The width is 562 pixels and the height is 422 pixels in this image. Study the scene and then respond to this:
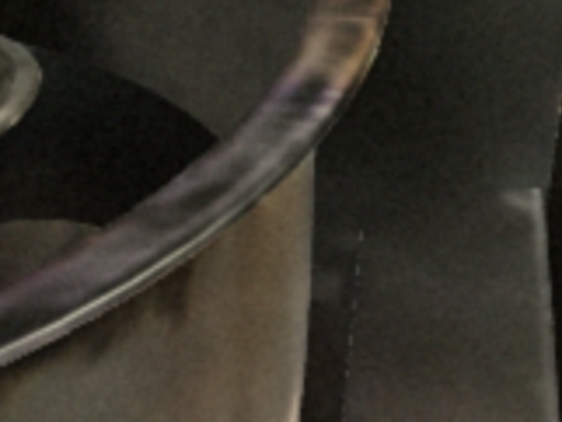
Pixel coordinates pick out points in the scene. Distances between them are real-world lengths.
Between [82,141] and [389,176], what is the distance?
16.2cm

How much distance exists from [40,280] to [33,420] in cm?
3.5

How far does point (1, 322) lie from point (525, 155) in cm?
37.0

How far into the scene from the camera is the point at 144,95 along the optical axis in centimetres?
49.6

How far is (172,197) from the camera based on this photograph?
27.2 centimetres

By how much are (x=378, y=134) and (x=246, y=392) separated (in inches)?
10.24

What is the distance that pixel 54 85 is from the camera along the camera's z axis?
0.502 m

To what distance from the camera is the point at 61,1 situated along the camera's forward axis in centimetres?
51.8

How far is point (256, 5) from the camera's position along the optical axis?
43.4 cm

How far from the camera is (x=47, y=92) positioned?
0.498m

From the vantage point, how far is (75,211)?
441mm

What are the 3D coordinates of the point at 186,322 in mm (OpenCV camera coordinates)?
(-19, 23, 301)

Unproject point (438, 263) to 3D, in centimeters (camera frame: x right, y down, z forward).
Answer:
(5.9, 2.0, 55.1)

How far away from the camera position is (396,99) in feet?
1.886

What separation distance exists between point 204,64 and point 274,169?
0.681 ft

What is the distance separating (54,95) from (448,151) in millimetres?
168

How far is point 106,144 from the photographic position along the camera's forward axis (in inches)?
18.56

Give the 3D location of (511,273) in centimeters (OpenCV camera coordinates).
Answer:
(8.6, 2.3, 54.6)
